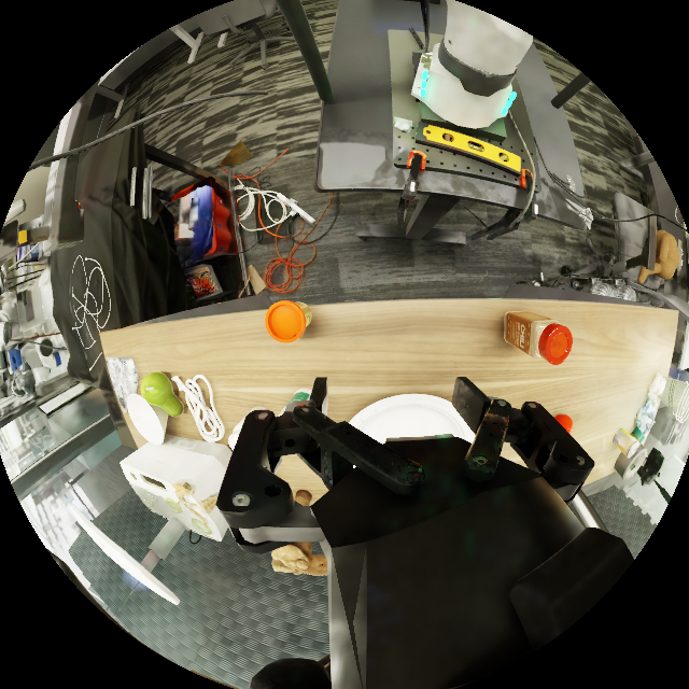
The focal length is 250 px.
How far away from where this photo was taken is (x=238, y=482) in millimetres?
64

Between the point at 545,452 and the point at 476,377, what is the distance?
256 mm

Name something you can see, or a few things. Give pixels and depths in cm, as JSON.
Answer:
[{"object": "white appliance", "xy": [195, 467], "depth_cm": 34.2}, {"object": "spirit level", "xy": [425, 131], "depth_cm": 30.6}, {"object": "spice bottle", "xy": [531, 326], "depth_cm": 22.6}, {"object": "red bin", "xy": [199, 247], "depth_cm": 104.2}, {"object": "crumpled plastic packet", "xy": [123, 367], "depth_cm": 41.0}]

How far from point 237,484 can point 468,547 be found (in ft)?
0.212

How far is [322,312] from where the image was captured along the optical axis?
0.333 metres

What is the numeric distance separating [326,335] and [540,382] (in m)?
0.349

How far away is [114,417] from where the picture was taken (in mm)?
663

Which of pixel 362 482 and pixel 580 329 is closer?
pixel 362 482

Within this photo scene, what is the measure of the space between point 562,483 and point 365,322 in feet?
0.943

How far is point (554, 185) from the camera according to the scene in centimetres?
30.7

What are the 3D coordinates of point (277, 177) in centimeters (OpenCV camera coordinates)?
(-40.9, -101.8, 124.1)

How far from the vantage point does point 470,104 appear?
224 mm

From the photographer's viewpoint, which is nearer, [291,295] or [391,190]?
[391,190]

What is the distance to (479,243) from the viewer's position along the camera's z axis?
3.896ft

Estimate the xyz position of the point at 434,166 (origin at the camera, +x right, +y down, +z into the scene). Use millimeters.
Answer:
(157, -311, 338)

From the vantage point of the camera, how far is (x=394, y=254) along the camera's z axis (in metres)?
1.282

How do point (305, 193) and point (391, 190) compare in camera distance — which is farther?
point (305, 193)

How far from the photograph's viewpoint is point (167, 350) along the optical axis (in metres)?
0.395
